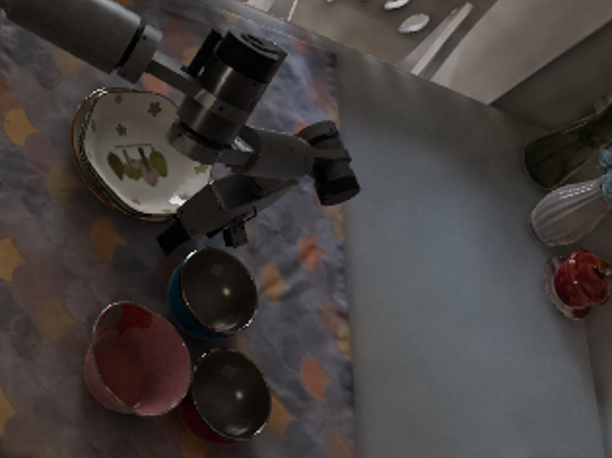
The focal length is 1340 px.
- which one closer to camera, the blue steel bowl @ x=212, y=305 or the green glass vase @ x=595, y=132?
- The blue steel bowl is in front.
- which one closer to camera, the magenta steel bowl @ x=210, y=408 or the white ribbed vase @ x=552, y=228?
- The magenta steel bowl is in front.
- which one closer to camera, point x=195, y=410 or point x=447, y=224?
- Point x=195, y=410 is in front.
